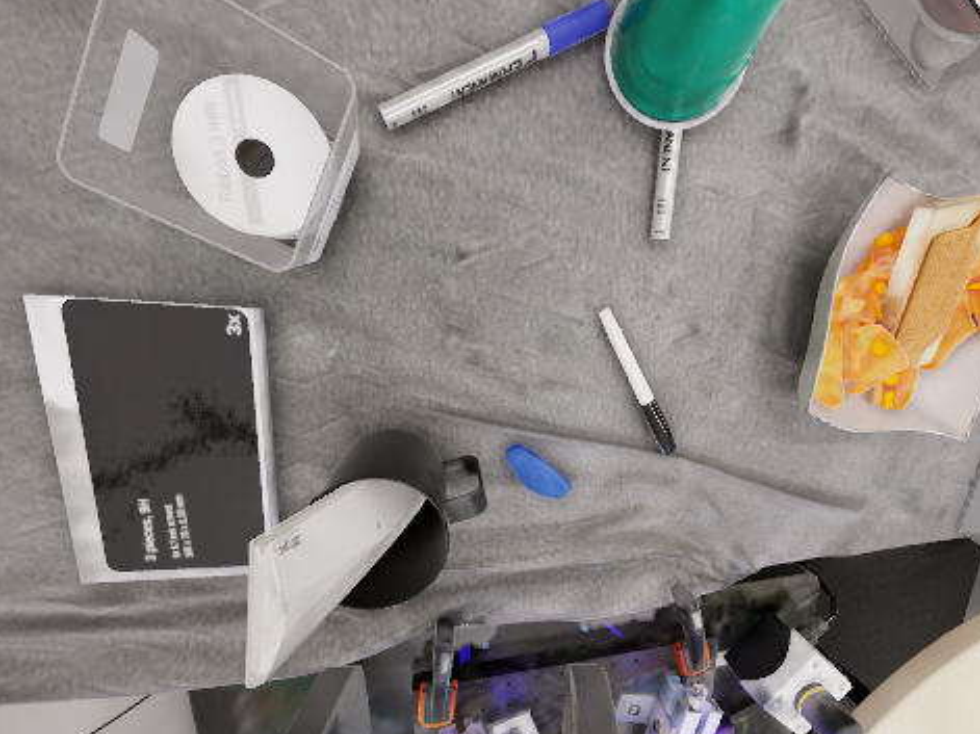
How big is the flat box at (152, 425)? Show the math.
Actual size ≈ 19.1 cm
Opposite edges: (143, 301), (164, 577)
Apparent size = √((164 − 143)² + (577 − 301)²) = 277 px
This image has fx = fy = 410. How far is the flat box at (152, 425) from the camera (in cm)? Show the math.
Distance = focal length × actual size ÷ apparent size = 410 × 19.1 ÷ 277 = 28.3 cm
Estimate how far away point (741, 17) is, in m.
0.21
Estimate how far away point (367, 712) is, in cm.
7.9
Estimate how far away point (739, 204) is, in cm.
33.2
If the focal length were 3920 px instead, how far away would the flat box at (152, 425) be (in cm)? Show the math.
Distance = focal length × actual size ÷ apparent size = 3920 × 19.1 ÷ 277 = 270.3 cm
